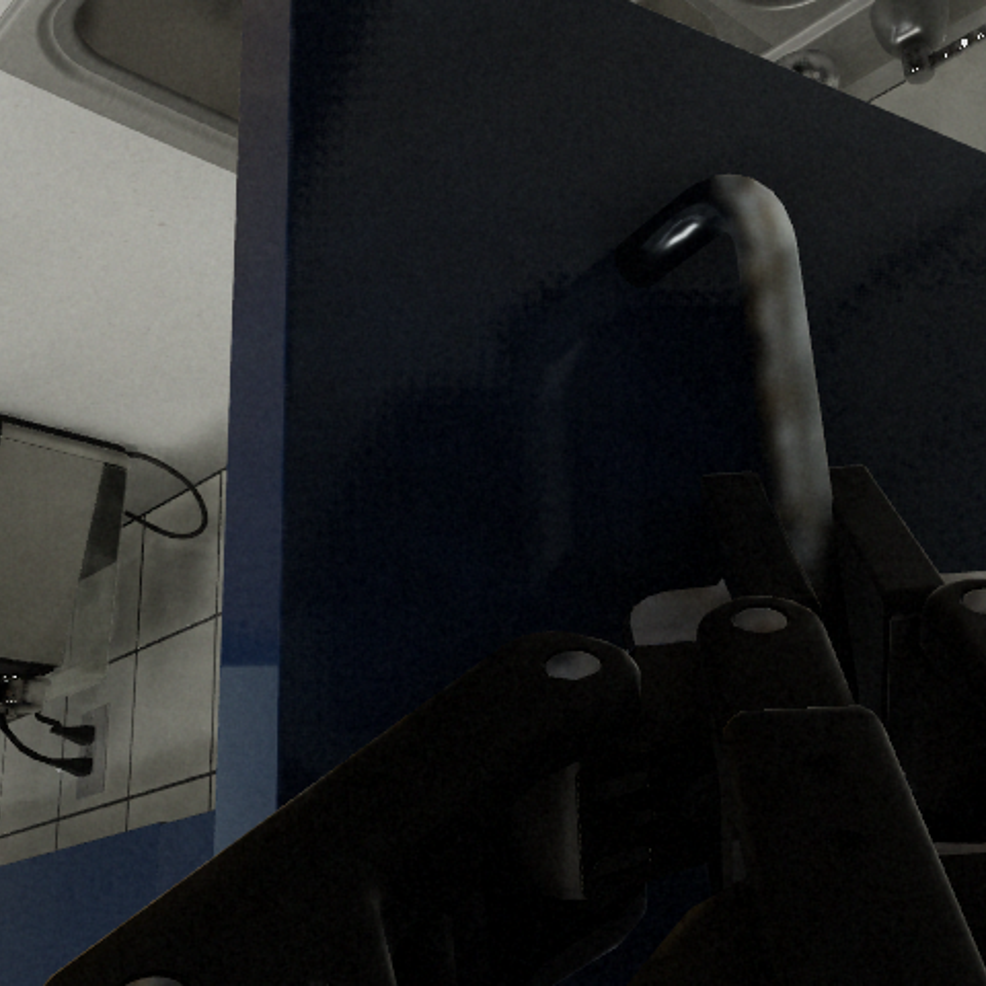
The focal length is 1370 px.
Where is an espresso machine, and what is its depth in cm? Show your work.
Location: (46, 524)
Endpoints: (12, 673), (63, 430)
Apparent size = √((63 − 12)² + (673 − 430)²) = 248 px
True size ≈ 30.5 cm
Distance = focal length × true size / apparent size = 1370 × 30.5 / 248 = 168.5 cm
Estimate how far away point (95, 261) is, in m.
1.333
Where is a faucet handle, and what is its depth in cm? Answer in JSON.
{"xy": [919, 60], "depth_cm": 102.2}
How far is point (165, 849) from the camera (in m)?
0.998
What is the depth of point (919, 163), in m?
0.243
